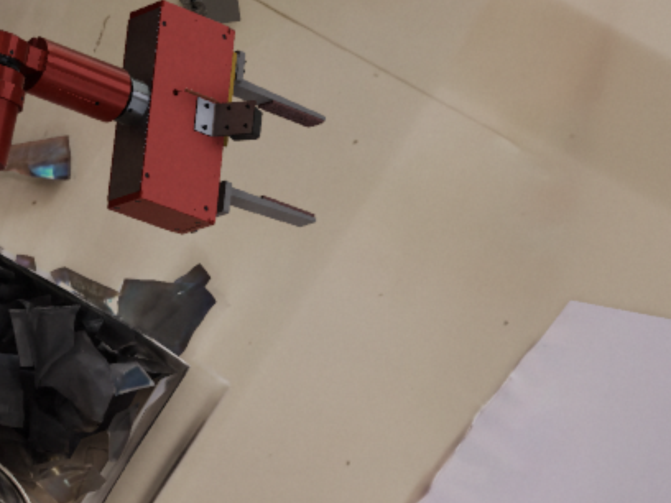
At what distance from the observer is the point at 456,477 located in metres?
2.949

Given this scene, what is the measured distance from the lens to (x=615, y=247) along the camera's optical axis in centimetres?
303.1

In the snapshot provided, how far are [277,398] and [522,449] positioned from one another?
236 mm

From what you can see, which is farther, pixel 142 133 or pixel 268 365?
pixel 268 365

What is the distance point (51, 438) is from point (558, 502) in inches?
18.77

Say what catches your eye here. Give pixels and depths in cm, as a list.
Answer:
- dark grey rectangular sheet (5, 405): 291.8 cm

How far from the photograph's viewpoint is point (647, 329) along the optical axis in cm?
300.1

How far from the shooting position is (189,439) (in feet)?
9.717

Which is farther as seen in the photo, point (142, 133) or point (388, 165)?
point (388, 165)

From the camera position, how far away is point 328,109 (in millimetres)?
3077

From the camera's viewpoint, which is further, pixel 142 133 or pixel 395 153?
pixel 395 153

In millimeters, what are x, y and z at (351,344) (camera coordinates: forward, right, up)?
(2995, 15, -89)

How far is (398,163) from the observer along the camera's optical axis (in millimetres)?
3058

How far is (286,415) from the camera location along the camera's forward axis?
2.971m

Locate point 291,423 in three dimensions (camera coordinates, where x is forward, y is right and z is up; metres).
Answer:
(2.968, -0.041, -0.162)

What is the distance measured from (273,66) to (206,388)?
0.338m

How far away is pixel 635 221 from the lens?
9.975 ft

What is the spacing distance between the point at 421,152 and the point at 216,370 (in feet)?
0.979
